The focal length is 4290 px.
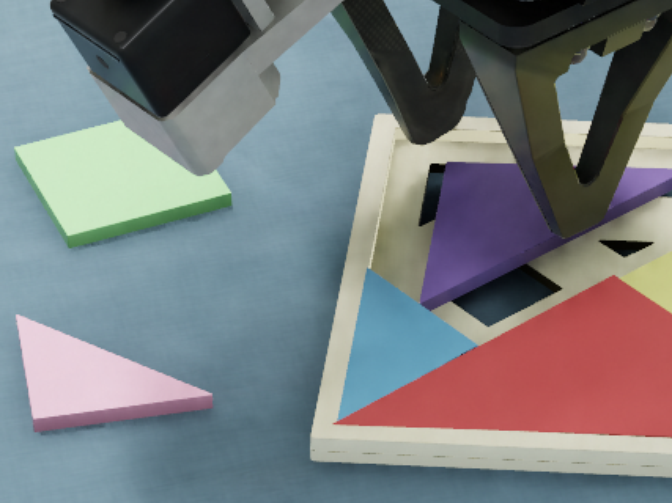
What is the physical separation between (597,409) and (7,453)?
13.6 centimetres

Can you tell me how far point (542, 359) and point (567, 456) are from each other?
0.112ft

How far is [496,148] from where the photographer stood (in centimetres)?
107.3

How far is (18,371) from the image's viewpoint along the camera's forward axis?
1.012 metres

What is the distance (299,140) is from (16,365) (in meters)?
0.112

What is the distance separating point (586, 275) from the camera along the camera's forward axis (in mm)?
1026

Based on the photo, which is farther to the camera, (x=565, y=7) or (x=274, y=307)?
(x=274, y=307)

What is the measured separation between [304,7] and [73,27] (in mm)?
52

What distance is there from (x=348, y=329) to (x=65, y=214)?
0.294 ft

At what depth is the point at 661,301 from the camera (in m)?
1.010

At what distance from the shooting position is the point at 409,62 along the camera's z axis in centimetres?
104.2

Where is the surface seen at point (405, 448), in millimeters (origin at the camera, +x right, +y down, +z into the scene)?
(16, 45, 972)

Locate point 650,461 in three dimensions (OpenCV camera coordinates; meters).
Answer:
(0.071, 0.047, 0.965)

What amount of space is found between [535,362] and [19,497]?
4.85 inches

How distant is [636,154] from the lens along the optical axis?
106.7 cm

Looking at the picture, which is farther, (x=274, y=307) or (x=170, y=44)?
(x=274, y=307)

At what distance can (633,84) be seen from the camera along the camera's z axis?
3.292ft

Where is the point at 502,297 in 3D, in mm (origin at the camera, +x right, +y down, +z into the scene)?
(40, 11, 1026)

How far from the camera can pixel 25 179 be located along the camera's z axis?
1.077 m

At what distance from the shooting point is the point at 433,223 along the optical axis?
3.436 feet
